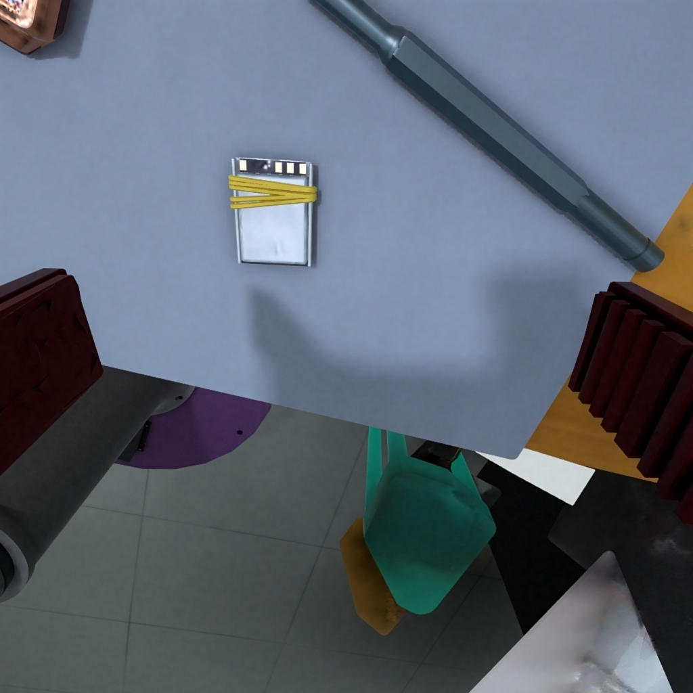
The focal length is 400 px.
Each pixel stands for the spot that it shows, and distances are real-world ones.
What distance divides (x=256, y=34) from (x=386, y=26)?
3.4 centimetres

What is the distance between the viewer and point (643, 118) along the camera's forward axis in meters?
0.12

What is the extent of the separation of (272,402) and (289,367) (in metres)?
0.02

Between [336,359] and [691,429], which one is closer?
[691,429]

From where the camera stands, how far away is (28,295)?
0.06 m

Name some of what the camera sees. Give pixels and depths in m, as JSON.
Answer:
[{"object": "yellow rubber bands", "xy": [299, 191], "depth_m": 0.119}, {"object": "precision screwdriver", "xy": [534, 157], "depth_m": 0.113}, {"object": "silver battery", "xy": [292, 248], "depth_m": 0.127}]

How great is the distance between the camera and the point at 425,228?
13.0cm

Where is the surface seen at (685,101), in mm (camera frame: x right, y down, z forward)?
(97, -70, 116)

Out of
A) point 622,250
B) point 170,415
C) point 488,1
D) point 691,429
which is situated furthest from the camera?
point 170,415

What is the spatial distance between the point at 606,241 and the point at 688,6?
0.06 meters

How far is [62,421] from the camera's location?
49.5 cm

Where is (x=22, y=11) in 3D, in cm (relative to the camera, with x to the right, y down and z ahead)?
(-7.6, -7.9, 9.5)

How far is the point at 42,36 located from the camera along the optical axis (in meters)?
0.10

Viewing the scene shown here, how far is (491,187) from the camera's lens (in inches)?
4.92

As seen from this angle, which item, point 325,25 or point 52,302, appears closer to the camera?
point 52,302

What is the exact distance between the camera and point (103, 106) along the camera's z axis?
113 mm

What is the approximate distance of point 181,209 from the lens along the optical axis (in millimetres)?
126

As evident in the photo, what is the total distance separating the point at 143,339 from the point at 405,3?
0.13 meters
